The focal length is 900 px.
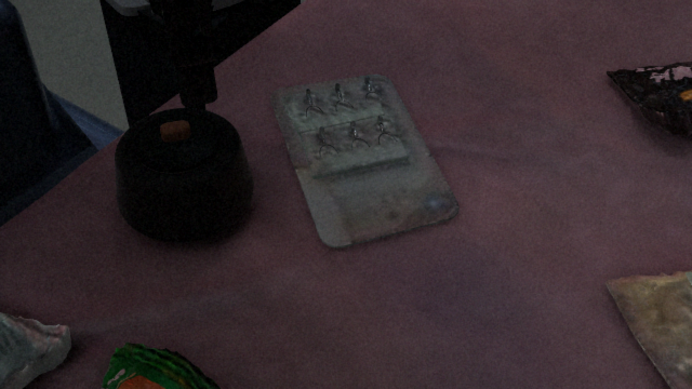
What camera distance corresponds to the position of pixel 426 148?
696 mm

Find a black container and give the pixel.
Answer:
(173,199)

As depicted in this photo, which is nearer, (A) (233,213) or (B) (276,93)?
(A) (233,213)

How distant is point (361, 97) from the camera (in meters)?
0.733

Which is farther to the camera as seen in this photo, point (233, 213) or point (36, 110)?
point (36, 110)

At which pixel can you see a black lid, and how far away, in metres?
[162,146], 0.611 metres

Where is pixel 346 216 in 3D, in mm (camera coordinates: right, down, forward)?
(0, 16, 645)

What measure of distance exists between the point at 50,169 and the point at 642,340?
60.7cm

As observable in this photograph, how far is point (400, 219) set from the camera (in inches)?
25.29

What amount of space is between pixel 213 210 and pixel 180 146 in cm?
4.9

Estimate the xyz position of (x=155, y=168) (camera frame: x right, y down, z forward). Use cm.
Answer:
(-12.8, -1.8, 60.1)

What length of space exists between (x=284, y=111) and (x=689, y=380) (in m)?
0.365

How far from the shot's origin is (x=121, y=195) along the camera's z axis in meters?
0.620

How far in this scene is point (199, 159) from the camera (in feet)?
1.987

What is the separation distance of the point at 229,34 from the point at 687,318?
48.6cm

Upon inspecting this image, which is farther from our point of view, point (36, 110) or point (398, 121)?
point (36, 110)

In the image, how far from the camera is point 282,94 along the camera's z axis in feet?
2.437

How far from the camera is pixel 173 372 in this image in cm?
52.7

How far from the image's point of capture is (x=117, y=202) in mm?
639
